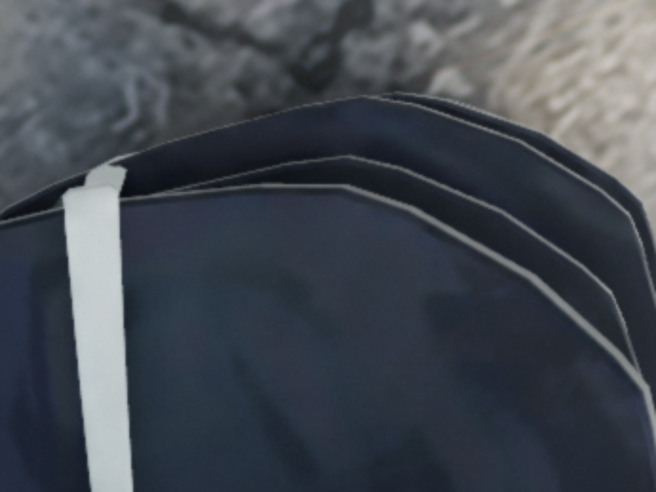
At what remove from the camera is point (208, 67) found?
0.439 ft

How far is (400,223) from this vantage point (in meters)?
0.081

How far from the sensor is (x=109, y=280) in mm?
82

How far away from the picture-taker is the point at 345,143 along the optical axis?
0.361ft

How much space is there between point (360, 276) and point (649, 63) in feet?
0.257

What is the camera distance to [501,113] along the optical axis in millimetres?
141

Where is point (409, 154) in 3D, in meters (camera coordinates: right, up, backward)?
(0.009, 0.011, -0.110)

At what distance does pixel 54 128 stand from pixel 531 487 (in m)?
0.085

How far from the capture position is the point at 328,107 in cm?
10.9

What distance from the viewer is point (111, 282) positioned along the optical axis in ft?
0.269

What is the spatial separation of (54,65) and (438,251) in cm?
7.5

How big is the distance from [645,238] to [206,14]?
6.6cm

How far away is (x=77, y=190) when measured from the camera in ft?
0.267

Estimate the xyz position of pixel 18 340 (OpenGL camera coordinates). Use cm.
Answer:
(-2.9, -0.9, -8.4)

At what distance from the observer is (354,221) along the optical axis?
8.1 cm

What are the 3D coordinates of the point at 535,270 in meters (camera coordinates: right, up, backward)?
(0.023, -0.003, -0.106)

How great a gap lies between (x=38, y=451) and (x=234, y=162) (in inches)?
1.61

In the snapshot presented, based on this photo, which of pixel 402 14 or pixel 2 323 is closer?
pixel 2 323
